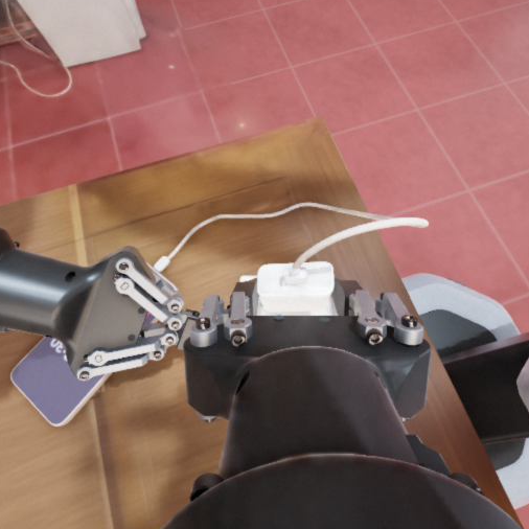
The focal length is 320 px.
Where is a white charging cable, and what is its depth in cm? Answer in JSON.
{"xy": [386, 224], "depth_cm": 15.3}
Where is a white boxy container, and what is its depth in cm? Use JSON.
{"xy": [99, 1], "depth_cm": 125.3}
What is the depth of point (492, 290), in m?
1.035
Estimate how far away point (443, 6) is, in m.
1.502
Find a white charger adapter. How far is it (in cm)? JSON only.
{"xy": [282, 295], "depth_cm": 20.6}
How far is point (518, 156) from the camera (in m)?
1.207
